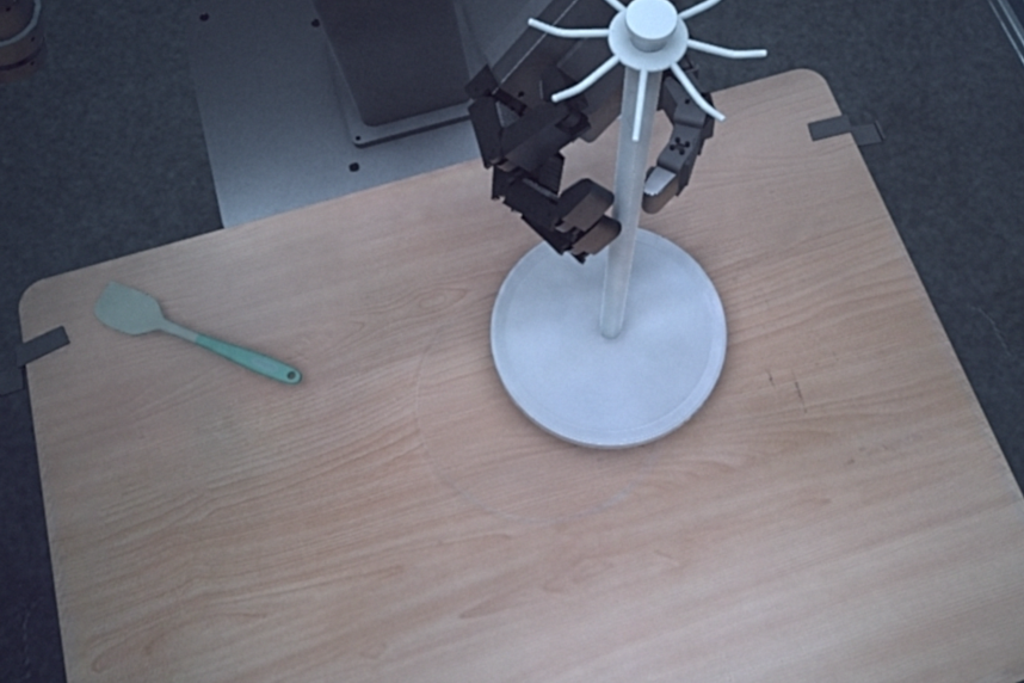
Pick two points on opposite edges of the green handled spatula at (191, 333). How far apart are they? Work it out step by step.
Actual size ~ 20.6 cm
Edge pixels: (98, 299), (301, 375)
Size in the image = sqrt((301 - 98)**2 + (375 - 299)**2) = 217 px
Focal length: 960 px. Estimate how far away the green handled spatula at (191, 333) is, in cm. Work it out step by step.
Distance from the camera = focal length * actual size / size in the image = 960 * 20.6 / 217 = 91.1 cm
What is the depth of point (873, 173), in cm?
162.4
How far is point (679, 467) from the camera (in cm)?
82.9
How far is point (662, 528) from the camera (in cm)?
81.1
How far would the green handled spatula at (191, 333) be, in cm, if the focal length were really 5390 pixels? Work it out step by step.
Distance from the camera = focal length * actual size / size in the image = 5390 * 20.6 / 217 = 511.7 cm
